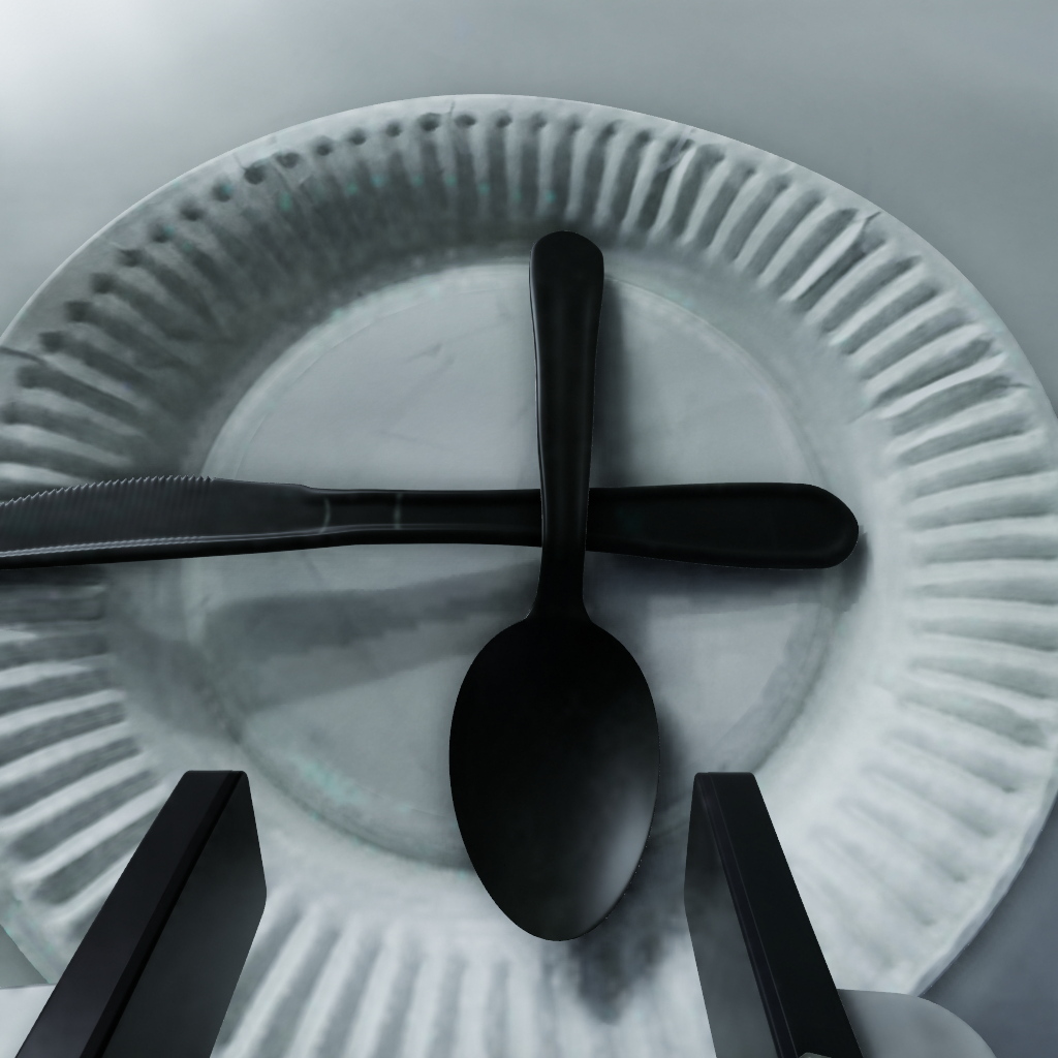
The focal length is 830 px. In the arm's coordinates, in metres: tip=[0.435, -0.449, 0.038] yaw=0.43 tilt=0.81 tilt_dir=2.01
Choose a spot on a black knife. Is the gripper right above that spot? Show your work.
Black knife: pixel (45, 518)
Spot straight below the gripper: (491, 834)
Offset right in the picture ≈ -0.088 m
Offset up in the picture ≈ 0.058 m
Picture right, in the arm's axes = (cos(yaw), sin(yaw)) = (cos(0.43), sin(0.43)) = (0.909, 0.417)
Picture up, in the arm's axes = (-sin(yaw), cos(yaw)) = (-0.417, 0.909)
Move = offset right × picture right + offset up × picture up = -0.088 × (0.909, 0.417) + 0.058 × (-0.417, 0.909) = (-0.104, 0.016) m
Target = tip + move = (0.435, -0.449) + (-0.104, 0.016) = (0.331, -0.433) m
Length of the move = √((-0.104)² + 0.016²) = 0.105 m
Lined up (within 0.02 m)? 0.105 ≥ 0.02, so no
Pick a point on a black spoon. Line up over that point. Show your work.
Black spoon: pixel (579, 799)
Spot straight below the gripper: (491, 834)
Offset right in the picture ≈ 0.015 m
Offset up in the picture ≈ 0.006 m
Picture right, in the arm's axes = (cos(yaw), sin(yaw)) = (cos(0.43), sin(0.43)) = (0.909, 0.417)
Picture up, in the arm's axes = (-sin(yaw), cos(yaw)) = (-0.417, 0.909)
Move = offset right × picture right + offset up × picture up = 0.015 × (0.909, 0.417) + 0.006 × (-0.417, 0.909) = (0.011, 0.012) m
Target = tip + move = (0.435, -0.449) + (0.011, 0.012) = (0.446, -0.437) m
Length of the move = √(0.011² + 0.012²) = 0.016 m
Lined up already (within 0.02 m)? 0.016 < 0.02, so yes
